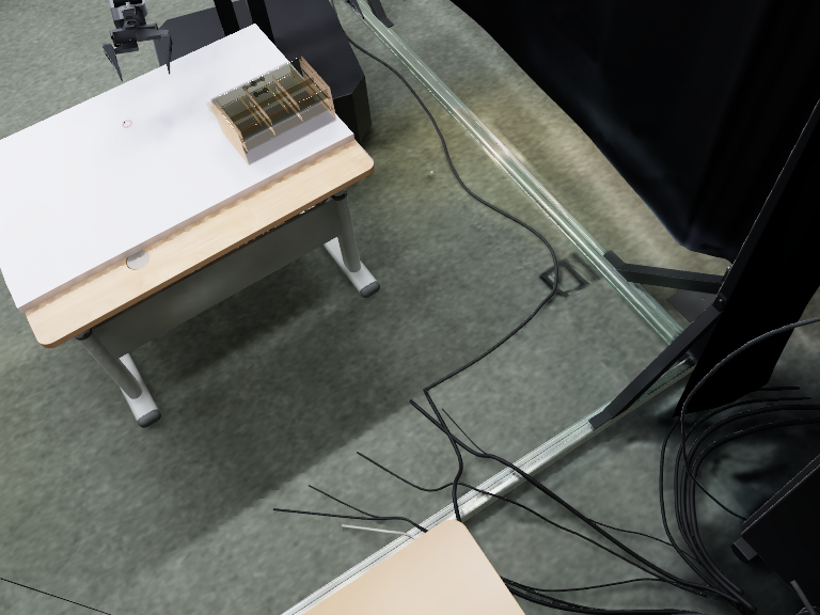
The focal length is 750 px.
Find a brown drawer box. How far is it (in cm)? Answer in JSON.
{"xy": [272, 107], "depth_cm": 163.6}
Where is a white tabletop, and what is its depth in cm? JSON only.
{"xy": [69, 200], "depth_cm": 166.9}
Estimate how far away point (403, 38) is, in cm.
278.9
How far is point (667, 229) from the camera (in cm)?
206.5
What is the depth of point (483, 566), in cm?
103.1
